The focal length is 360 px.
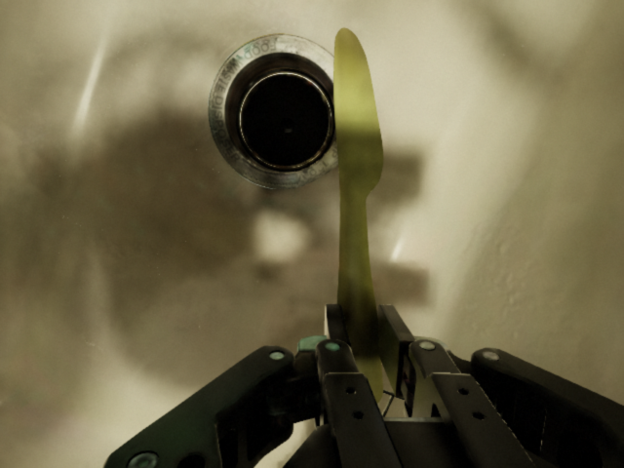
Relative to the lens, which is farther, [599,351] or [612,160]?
[612,160]

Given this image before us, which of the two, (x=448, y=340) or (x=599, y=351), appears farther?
(x=448, y=340)

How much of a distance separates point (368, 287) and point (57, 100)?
10.23 inches

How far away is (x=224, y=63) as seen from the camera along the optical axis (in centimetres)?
27.5

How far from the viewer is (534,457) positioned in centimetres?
7.9

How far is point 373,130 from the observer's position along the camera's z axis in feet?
0.55

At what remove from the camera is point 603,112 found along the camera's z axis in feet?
0.64

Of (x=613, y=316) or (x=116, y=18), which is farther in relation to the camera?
(x=116, y=18)

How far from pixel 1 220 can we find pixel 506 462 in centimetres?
33.2

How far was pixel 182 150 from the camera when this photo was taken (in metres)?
0.28

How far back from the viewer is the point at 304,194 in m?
0.29

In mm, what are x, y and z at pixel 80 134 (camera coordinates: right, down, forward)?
(-174, -75, 273)

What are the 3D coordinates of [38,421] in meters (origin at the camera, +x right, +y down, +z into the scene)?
(-0.226, 0.155, 0.301)

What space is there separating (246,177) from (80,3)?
0.530 feet

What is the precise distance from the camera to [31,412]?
0.991 feet

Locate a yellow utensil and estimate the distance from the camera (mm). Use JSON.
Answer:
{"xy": [356, 170], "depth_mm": 166}

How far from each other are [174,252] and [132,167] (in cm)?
7.3

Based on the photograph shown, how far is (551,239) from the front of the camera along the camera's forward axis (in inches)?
7.90
